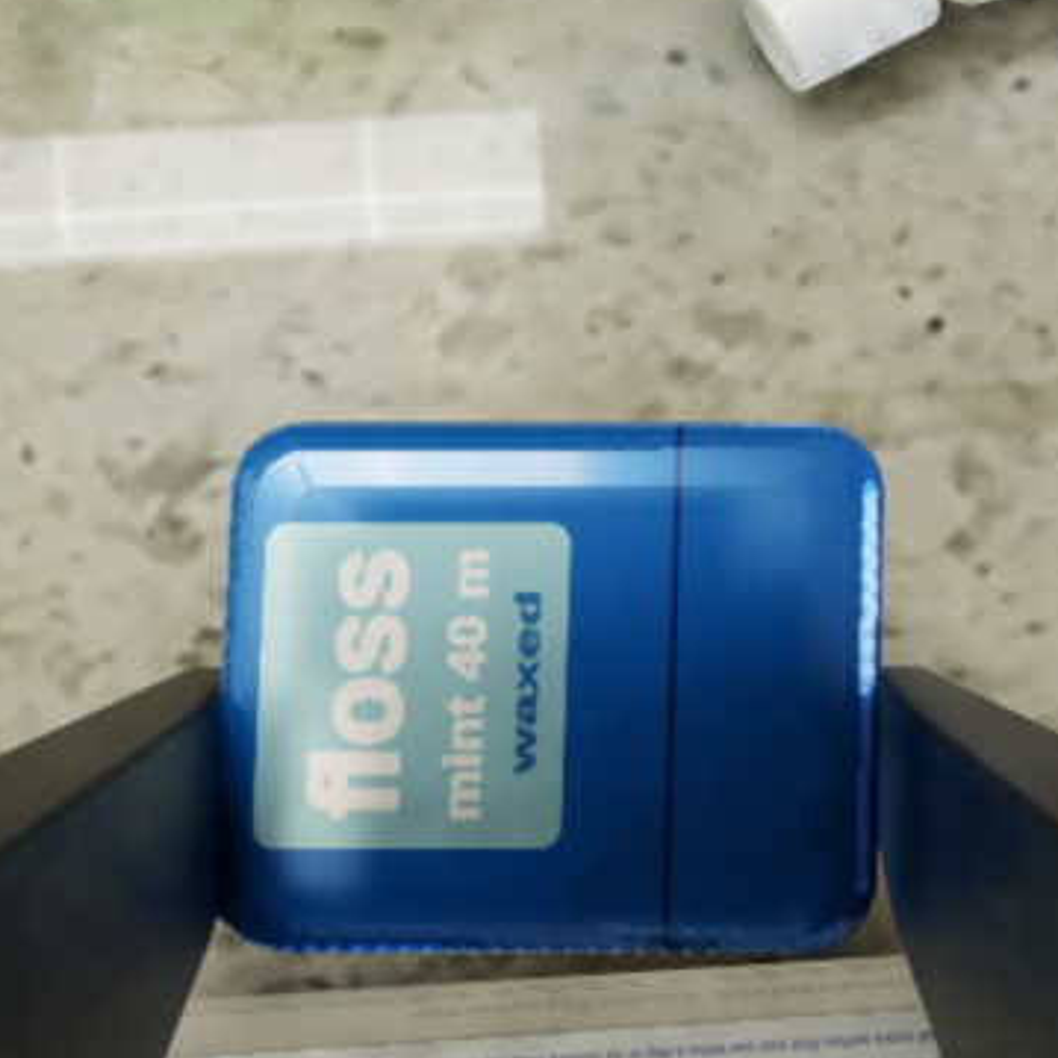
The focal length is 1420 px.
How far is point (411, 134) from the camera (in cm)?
18.6
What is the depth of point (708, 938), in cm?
10.6
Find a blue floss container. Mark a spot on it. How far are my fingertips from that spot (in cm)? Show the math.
Where the fingertips would meet: pixel (537, 729), depth: about 12.0 cm
Blue floss container: pixel (534, 620), depth: about 10.7 cm
Ahead = object depth - fingertip depth = 10.7 - 12.0 = -1.3 cm
Right of the fingertips: about 0.0 cm
Down from the fingertips: about -1.0 cm
Straight-line distance = sqrt(ahead^2 + right^2 + down^2) = sqrt((-1.3)^2 + 0.0^2 + (-1.0)^2) = 1.6 cm
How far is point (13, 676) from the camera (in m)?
0.184
